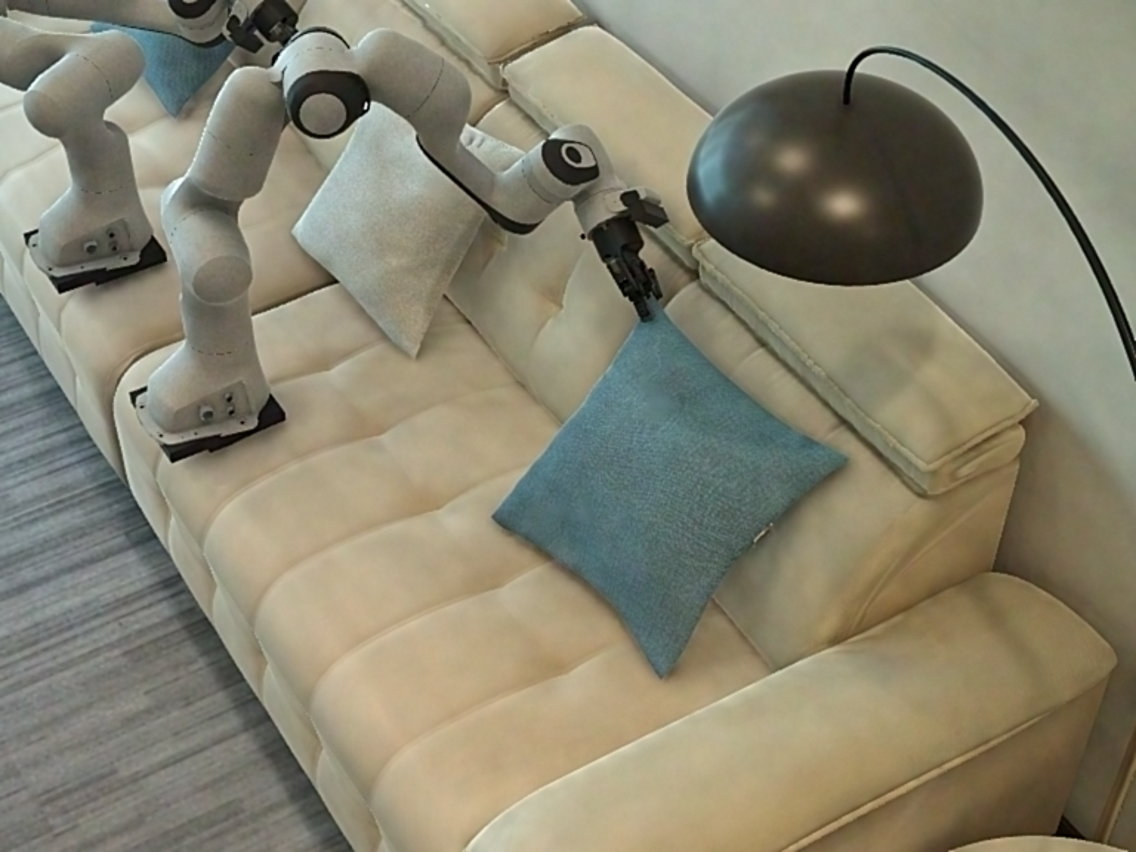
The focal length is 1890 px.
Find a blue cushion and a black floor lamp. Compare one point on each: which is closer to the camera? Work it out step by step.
Blue cushion: at (660, 420), depth ≈ 283.1 cm
Black floor lamp: at (823, 164), depth ≈ 228.4 cm
Depths: 228.4 < 283.1
Closer to the camera: black floor lamp
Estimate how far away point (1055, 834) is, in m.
3.099
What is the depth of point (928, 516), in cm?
271.2
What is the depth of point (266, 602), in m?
2.981
